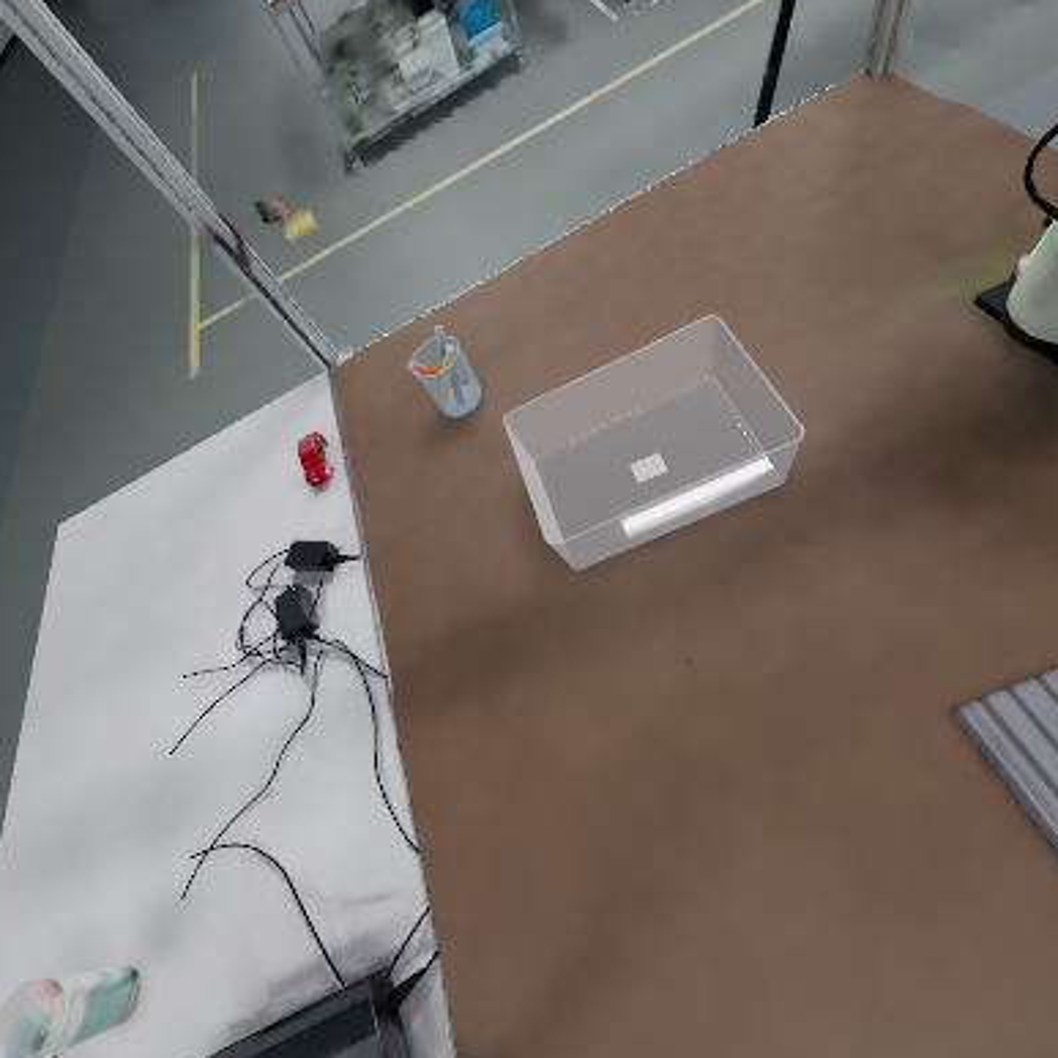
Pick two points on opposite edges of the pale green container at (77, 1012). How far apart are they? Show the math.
True size: about 8.2 cm
Edges: (47, 978), (77, 1043)
Apparent size = sqrt((77 - 47)^2 + (1043 - 978)^2) = 72 px
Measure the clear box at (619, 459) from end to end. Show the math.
True size: about 33.2 cm
Edges: (530, 502), (773, 387)
Apparent size = sqrt((773 - 530)^2 + (502 - 387)^2) = 269 px
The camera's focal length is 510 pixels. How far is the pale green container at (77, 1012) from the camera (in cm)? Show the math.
Distance from the camera = focal length * true size / apparent size = 510 * 8.2 / 72 = 58.1 cm
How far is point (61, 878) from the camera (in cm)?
76.7
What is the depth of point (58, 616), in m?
1.029
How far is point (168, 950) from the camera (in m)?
0.668
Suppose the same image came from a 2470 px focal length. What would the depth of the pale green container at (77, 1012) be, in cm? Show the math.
Distance from the camera = focal length * true size / apparent size = 2470 * 8.2 / 72 = 281.3 cm
